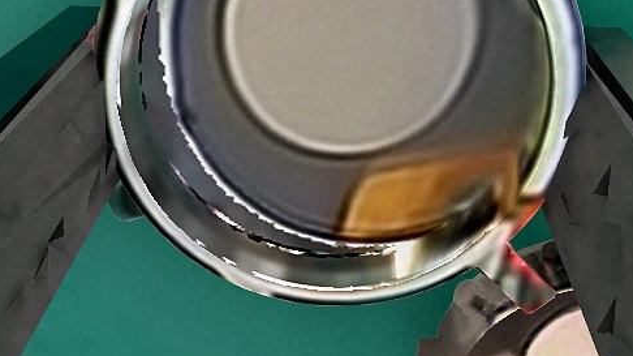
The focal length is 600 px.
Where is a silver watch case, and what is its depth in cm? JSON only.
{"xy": [265, 110], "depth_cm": 6.6}
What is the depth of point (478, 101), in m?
0.063
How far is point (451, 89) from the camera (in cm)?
6.3
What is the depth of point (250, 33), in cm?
6.2
